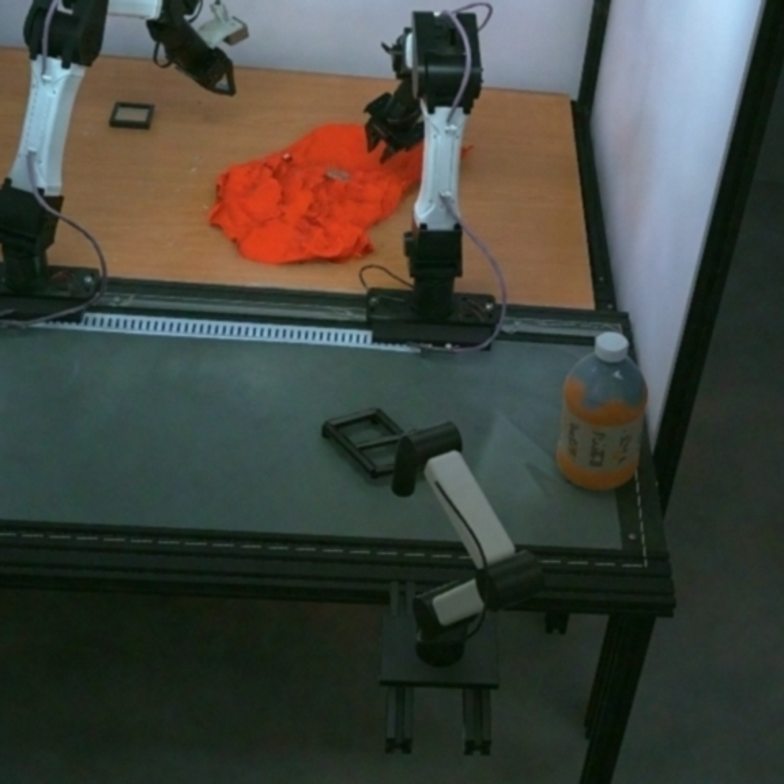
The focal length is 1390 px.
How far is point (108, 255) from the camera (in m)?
2.191
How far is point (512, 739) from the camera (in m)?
2.495
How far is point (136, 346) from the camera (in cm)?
203.5
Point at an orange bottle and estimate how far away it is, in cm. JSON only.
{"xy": [614, 451], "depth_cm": 185.8}
